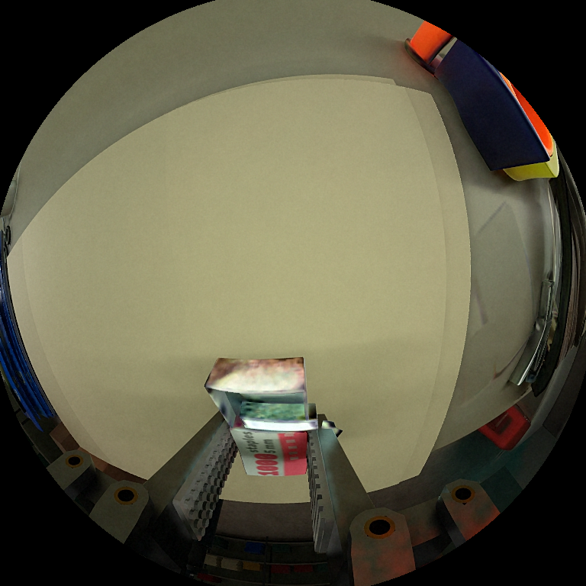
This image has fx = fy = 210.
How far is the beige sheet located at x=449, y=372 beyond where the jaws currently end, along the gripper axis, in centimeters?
4.8 cm
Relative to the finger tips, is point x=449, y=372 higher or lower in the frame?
higher
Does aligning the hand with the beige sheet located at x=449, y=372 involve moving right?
yes
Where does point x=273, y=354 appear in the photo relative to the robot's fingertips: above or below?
above
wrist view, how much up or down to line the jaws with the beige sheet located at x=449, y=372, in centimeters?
up 0.5 cm
